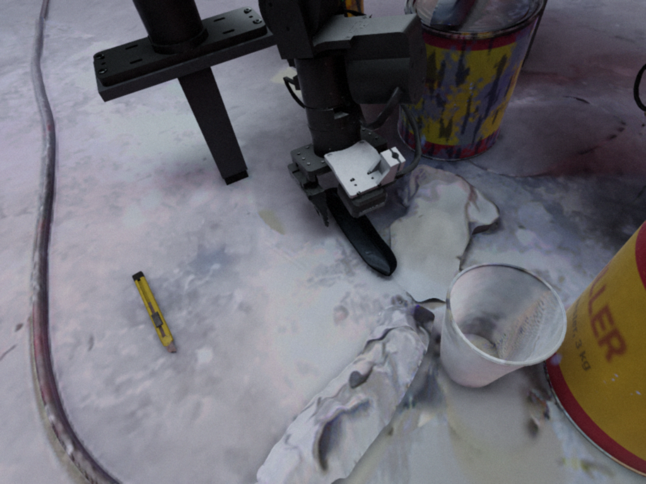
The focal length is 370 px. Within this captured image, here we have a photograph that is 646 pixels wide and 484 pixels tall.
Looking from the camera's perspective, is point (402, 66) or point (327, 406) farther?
point (327, 406)

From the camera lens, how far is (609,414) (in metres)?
0.301

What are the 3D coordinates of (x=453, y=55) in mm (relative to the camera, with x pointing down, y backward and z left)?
(-221, -438, -155)

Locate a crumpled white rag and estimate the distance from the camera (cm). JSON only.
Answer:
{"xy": [311, 445], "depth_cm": 32.2}

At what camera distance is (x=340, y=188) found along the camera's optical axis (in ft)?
1.269

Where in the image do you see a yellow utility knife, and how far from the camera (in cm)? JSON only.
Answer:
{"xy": [161, 324], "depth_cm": 45.1}

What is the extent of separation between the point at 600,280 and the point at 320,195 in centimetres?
27.4

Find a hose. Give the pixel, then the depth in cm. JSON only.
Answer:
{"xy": [59, 422], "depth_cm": 39.0}

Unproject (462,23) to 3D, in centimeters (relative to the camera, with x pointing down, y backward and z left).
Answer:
(-26.1, -43.9, -16.7)

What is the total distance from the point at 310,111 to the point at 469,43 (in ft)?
0.667

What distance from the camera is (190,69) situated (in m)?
0.426

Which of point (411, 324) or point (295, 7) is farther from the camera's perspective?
point (411, 324)

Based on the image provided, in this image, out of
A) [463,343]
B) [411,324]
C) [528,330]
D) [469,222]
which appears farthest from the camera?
[469,222]

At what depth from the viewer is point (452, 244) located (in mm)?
466

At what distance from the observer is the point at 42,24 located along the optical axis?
1.057 m

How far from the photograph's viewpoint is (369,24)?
1.072 ft

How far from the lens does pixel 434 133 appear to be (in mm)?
540

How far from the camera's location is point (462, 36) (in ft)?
1.363

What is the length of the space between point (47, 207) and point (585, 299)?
73.3 cm

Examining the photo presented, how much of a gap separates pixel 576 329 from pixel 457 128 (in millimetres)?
310
